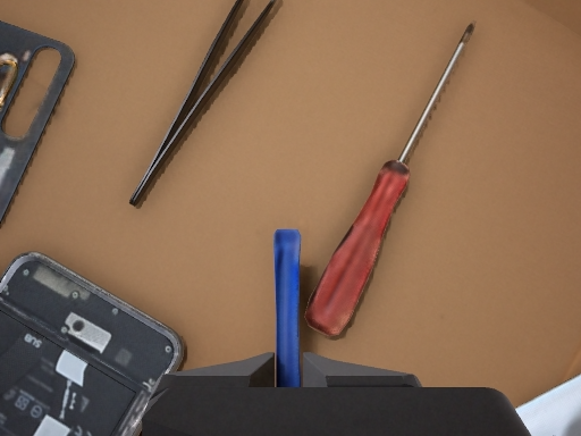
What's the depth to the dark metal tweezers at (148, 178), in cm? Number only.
26.3
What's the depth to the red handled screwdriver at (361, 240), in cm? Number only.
25.3
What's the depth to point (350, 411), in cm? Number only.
12.5
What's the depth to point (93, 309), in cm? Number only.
25.2
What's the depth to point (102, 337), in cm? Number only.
25.0
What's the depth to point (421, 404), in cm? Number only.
12.7
